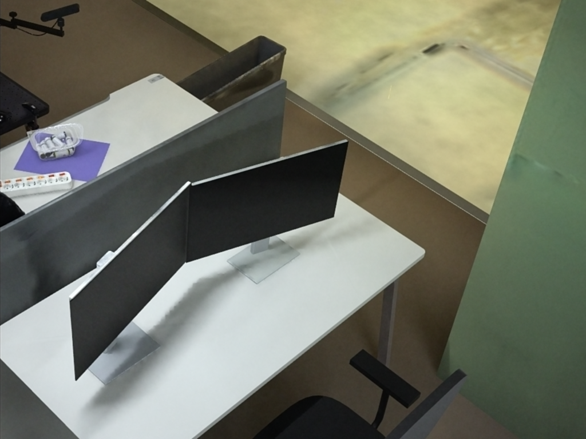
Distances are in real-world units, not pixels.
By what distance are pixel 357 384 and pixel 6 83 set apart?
80.21 inches

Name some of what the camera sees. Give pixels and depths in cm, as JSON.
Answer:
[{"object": "clear plastic container", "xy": [62, 143], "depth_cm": 377.5}, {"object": "white power strip", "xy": [54, 179], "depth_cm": 373.8}]

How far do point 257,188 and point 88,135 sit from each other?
106.5 cm

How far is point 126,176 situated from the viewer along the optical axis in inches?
130.18

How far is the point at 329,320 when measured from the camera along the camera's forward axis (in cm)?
338.6

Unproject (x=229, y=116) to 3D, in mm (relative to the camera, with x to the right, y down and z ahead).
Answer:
(-243, -393, 3592)

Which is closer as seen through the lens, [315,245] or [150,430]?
[150,430]

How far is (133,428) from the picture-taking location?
9.718 feet

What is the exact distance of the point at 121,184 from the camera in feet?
10.854

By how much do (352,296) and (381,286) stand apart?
0.428 ft

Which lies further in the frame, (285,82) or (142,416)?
(285,82)

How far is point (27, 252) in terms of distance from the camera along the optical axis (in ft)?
10.234

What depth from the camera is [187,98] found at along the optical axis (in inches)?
168.68

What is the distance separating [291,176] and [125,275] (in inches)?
28.81

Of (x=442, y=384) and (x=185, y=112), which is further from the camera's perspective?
(x=185, y=112)

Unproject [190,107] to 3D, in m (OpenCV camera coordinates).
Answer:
(-0.460, -0.501, 4.232)

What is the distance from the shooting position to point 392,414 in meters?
3.999

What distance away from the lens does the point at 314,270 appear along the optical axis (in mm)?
3564
